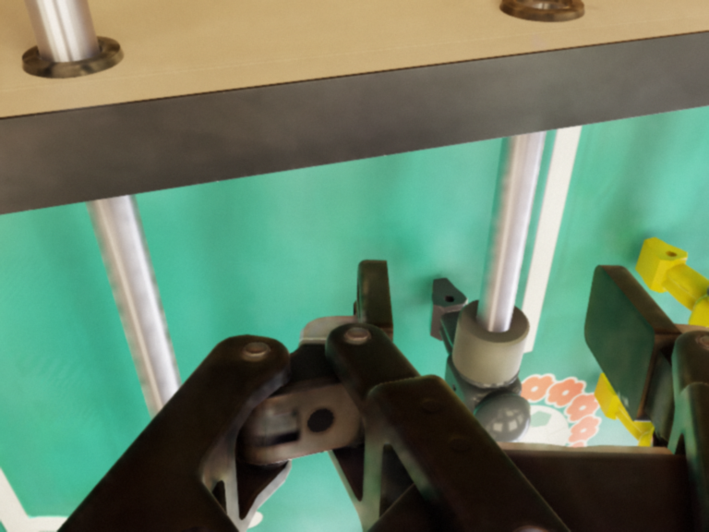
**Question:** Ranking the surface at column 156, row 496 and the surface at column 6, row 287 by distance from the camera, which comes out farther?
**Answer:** The farther one is the surface at column 6, row 287.

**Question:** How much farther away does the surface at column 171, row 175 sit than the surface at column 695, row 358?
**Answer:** The surface at column 171, row 175 is 62 mm farther back.

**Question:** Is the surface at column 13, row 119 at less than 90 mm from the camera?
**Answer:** No

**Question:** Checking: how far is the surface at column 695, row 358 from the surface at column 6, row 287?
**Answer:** I'd say 294 mm.

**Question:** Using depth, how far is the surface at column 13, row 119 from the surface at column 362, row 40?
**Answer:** About 99 mm, straight-line.

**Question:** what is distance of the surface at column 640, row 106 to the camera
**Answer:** Its depth is about 213 mm.

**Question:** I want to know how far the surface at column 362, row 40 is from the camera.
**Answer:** 199 mm.

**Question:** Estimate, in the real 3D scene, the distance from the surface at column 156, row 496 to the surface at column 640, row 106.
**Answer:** Somewhere around 192 mm.

